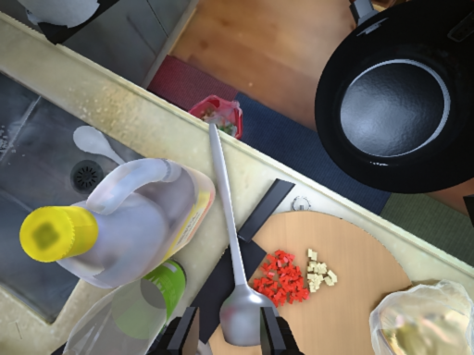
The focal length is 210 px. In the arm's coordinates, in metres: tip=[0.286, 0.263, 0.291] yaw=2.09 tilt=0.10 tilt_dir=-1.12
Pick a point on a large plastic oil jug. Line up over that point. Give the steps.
Large plastic oil jug: pixel (161, 197)
Where the gripper would land: (247, 243)
Offset right in the picture ≈ -0.089 m
Offset up in the picture ≈ 0.073 m
Picture right, in the arm's axes = (cos(yaw), sin(yaw)) = (cos(2.09), sin(2.09)) = (-0.496, 0.868)
Picture up, in the arm's axes = (-sin(yaw), cos(yaw)) = (-0.868, -0.496)
Move = offset right × picture right + offset up × picture up = -0.089 × (-0.496, 0.868) + 0.073 × (-0.868, -0.496) = (-0.019, -0.113) m
Target = tip + move = (0.286, 0.263) + (-0.019, -0.113) = (0.267, 0.150) m
Distance to move = √((-0.019)² + (-0.113)²) = 0.115 m
Lined up before the move (within 0.02 m)? 0.115 ≥ 0.02, so no
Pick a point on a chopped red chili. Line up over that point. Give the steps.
Chopped red chili: pixel (280, 297)
Where the gripper would land: (247, 243)
Offset right in the picture ≈ 0.052 m
Offset up in the picture ≈ -0.082 m
Picture right, in the arm's axes = (cos(yaw), sin(yaw)) = (cos(2.09), sin(2.09)) = (-0.496, 0.868)
Picture up, in the arm's axes = (-sin(yaw), cos(yaw)) = (-0.868, -0.496)
Move = offset right × picture right + offset up × picture up = 0.052 × (-0.496, 0.868) + (-0.082) × (-0.868, -0.496) = (0.045, 0.086) m
Target = tip + move = (0.286, 0.263) + (0.045, 0.086) = (0.331, 0.349) m
Distance to move = √(0.045² + 0.086²) = 0.097 m
Lined up before the move (within 0.02 m)? 0.097 ≥ 0.02, so no
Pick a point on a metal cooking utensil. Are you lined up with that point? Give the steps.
Metal cooking utensil: pixel (247, 307)
Where the gripper would land: (247, 243)
Offset right in the picture ≈ 0.001 m
Offset up in the picture ≈ -0.089 m
Picture right, in the arm's axes = (cos(yaw), sin(yaw)) = (cos(2.09), sin(2.09)) = (-0.496, 0.868)
Picture up, in the arm's axes = (-sin(yaw), cos(yaw)) = (-0.868, -0.496)
Move = offset right × picture right + offset up × picture up = 0.001 × (-0.496, 0.868) + (-0.089) × (-0.868, -0.496) = (0.077, 0.045) m
Target = tip + move = (0.286, 0.263) + (0.077, 0.045) = (0.363, 0.308) m
Distance to move = √(0.077² + 0.045²) = 0.089 m
Lined up (within 0.02 m)? 0.089 ≥ 0.02, so no
